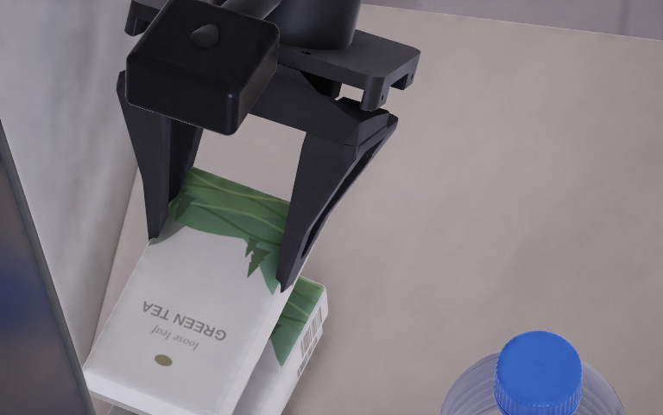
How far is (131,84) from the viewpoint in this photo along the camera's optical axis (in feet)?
2.36

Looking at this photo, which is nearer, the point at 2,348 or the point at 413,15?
the point at 2,348

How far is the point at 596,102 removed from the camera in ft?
3.21

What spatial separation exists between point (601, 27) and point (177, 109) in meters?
0.67

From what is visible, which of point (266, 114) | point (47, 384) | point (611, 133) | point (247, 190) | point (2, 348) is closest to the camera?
point (2, 348)

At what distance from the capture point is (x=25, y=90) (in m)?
0.77

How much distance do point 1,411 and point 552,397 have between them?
1.017 ft

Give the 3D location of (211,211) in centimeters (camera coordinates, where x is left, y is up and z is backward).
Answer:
(4.8, -0.2, -84.3)

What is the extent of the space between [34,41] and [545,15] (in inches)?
24.69

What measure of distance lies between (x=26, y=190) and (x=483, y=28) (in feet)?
0.96

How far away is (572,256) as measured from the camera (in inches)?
36.97

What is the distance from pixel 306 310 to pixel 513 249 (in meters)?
0.12

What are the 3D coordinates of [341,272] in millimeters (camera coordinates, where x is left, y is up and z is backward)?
(-4, -29, -940)

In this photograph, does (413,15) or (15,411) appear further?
(413,15)

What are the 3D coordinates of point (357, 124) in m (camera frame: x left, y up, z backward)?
(-0.010, 0.030, -0.778)

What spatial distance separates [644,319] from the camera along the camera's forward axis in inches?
36.31

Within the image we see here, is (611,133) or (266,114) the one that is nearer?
(266,114)

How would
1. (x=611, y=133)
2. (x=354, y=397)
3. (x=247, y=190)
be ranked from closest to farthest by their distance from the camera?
(x=247, y=190) → (x=354, y=397) → (x=611, y=133)

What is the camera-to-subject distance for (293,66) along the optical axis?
0.78 meters

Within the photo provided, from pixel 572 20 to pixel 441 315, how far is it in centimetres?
46.1

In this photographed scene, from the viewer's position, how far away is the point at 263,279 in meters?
0.83

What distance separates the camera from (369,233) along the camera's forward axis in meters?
0.95

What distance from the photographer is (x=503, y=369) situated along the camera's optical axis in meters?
0.70
